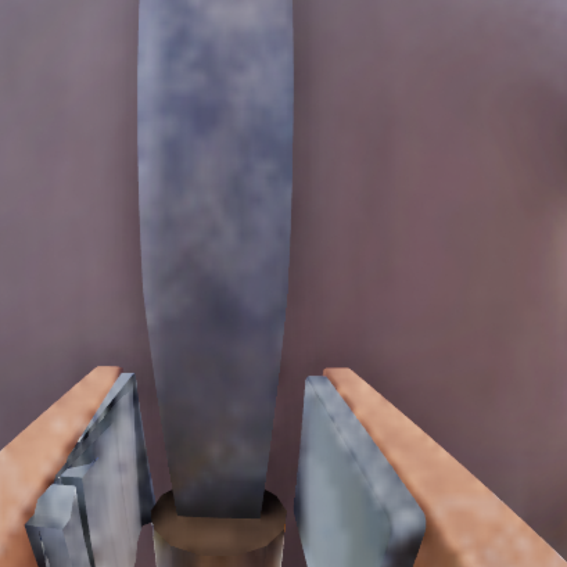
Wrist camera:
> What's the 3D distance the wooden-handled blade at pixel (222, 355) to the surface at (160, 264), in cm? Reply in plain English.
roughly 1.5 centimetres
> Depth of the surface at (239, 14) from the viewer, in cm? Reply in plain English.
The camera is 5.1 centimetres from the surface at (239, 14).
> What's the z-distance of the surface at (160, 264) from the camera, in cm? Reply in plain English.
It's 5.2 centimetres away.
